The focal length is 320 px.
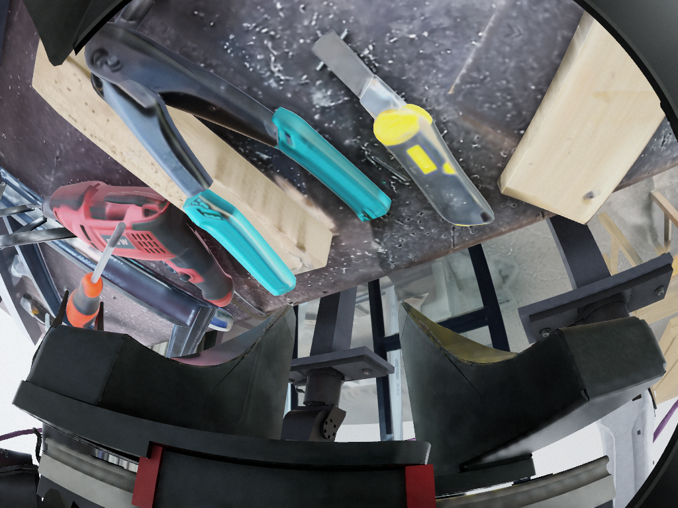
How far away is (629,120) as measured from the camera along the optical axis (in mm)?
157

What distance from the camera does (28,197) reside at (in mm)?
308

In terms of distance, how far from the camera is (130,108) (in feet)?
0.562

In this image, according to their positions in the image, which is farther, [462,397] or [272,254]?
[272,254]

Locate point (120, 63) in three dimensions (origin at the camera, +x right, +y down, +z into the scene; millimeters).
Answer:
(-141, -123, 150)

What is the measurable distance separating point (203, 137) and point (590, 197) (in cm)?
32.7

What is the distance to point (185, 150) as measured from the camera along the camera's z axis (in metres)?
0.200

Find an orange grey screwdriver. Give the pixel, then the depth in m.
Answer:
(84, 307), 0.207 m

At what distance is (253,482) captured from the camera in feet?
0.084

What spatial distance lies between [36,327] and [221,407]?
1516mm

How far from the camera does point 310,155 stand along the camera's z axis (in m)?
0.225

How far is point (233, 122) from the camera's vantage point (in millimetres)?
204

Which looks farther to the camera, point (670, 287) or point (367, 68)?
point (670, 287)

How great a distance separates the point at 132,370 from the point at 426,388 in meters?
0.088

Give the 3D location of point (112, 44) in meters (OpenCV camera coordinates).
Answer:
(-0.145, -0.134, 0.140)

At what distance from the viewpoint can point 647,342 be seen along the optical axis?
0.097 ft

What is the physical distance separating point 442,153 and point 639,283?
31.1cm
